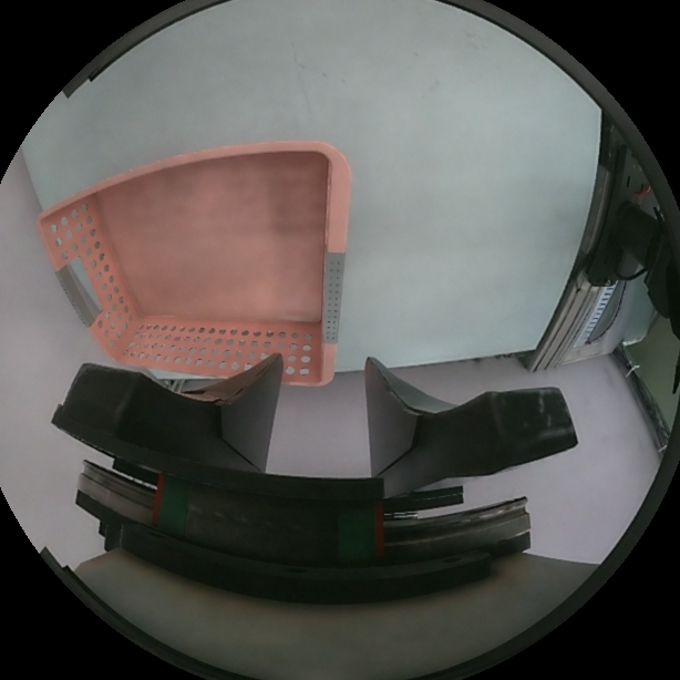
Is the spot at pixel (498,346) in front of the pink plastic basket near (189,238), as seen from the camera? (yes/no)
no
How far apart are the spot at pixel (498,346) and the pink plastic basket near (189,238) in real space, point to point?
around 42.8 centimetres
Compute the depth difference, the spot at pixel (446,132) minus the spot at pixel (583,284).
around -9.1 centimetres
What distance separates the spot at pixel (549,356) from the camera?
around 35.0 centimetres
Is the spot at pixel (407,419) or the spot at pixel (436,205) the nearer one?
the spot at pixel (407,419)
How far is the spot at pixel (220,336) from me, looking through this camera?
around 27.4 centimetres
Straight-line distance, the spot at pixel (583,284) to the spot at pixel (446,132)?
around 29.0 centimetres
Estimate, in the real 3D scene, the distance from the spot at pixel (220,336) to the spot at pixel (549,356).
around 52.9 centimetres
